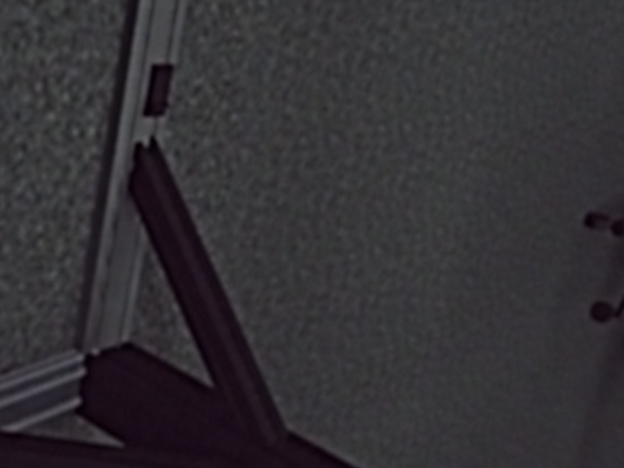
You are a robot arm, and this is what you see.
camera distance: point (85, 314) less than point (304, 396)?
Yes
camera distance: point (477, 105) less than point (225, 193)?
No
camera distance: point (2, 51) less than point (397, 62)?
Yes
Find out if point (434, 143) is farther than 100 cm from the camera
Yes
